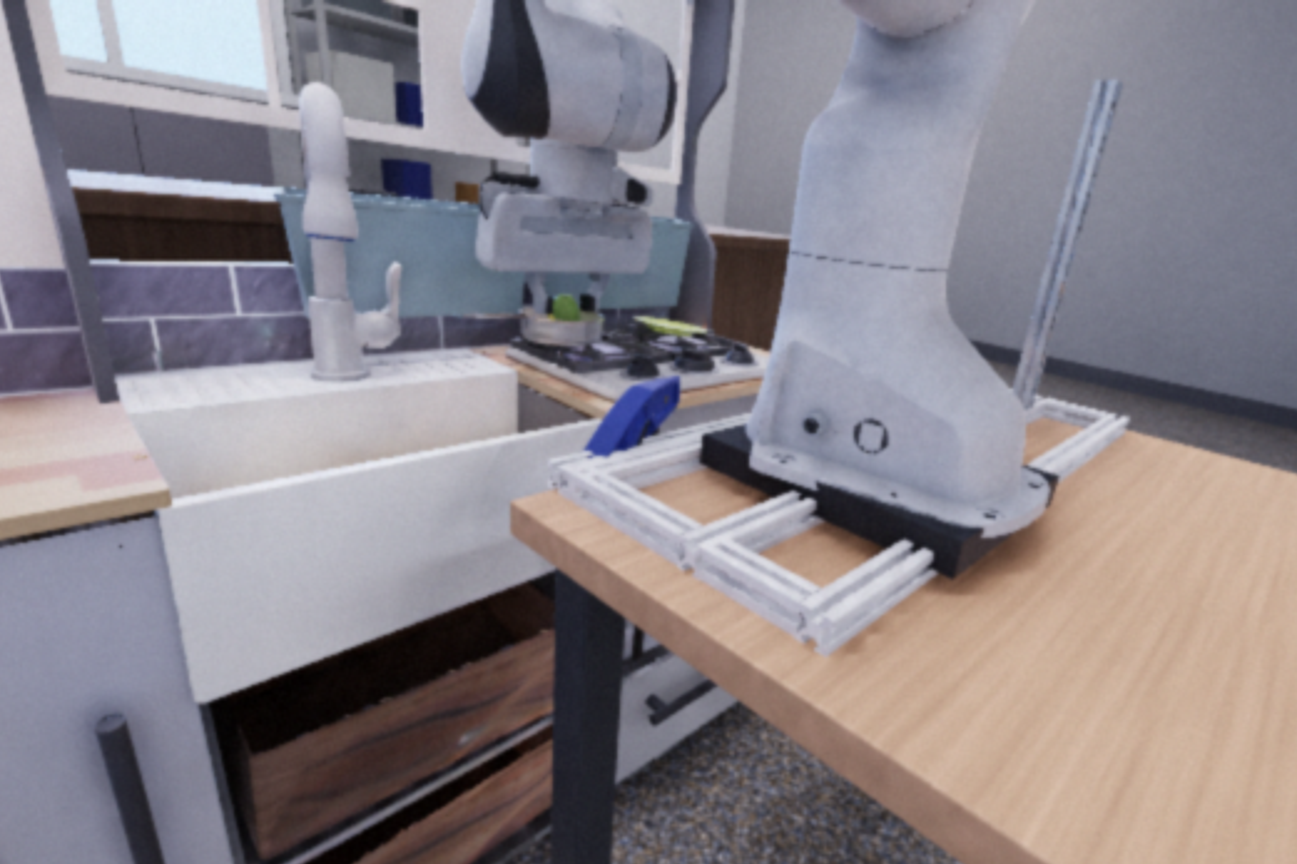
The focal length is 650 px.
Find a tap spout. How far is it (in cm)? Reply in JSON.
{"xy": [319, 148], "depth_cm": 46.4}
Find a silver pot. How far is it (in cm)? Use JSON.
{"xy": [571, 334], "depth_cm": 70.3}
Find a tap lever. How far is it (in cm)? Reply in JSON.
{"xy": [387, 327], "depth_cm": 63.1}
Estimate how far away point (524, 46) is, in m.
0.489
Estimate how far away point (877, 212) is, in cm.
39.5
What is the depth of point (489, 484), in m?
0.544
